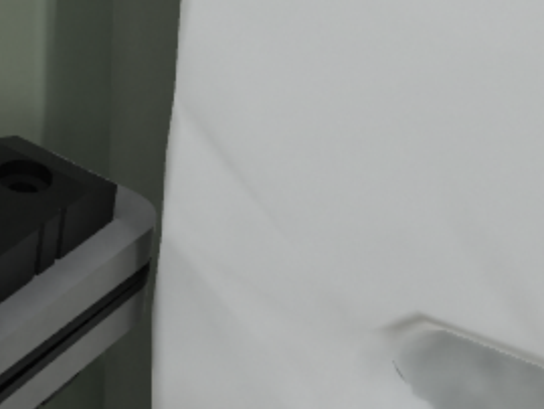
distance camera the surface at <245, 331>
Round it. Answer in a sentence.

The camera sees the surface at <245, 331> at a depth of 19 inches.

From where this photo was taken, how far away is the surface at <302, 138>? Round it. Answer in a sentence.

Judging by eye, the surface at <302, 138> is 18 inches from the camera.

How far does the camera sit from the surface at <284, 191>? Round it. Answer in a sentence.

Along the camera's viewing axis, the surface at <284, 191> is 18 inches out.

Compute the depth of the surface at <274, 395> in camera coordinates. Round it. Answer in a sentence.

From where the picture was taken, the surface at <274, 395> is about 19 inches away.

